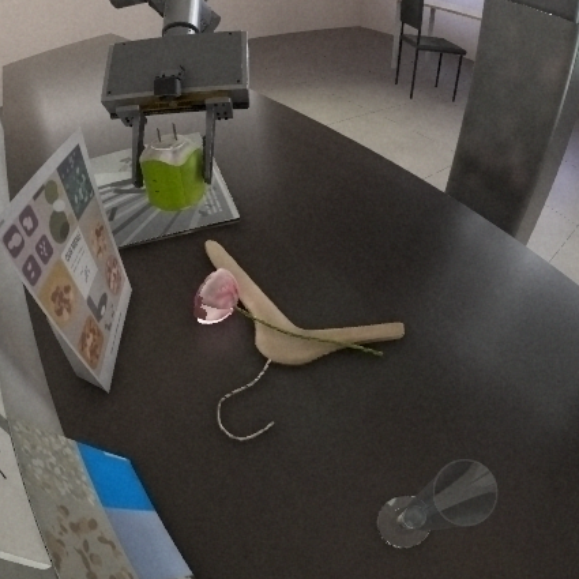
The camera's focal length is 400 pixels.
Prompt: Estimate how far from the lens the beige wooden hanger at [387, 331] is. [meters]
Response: Around 0.414 m.

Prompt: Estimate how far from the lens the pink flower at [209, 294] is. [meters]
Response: Around 0.392 m.

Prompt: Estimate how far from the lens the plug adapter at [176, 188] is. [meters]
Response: Around 0.382 m.

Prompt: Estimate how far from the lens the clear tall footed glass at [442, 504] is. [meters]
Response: Around 0.243 m.

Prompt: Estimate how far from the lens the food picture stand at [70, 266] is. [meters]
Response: Around 0.306 m.

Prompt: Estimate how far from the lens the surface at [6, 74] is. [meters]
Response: Around 1.293 m.

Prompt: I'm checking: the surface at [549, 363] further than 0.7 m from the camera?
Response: No.

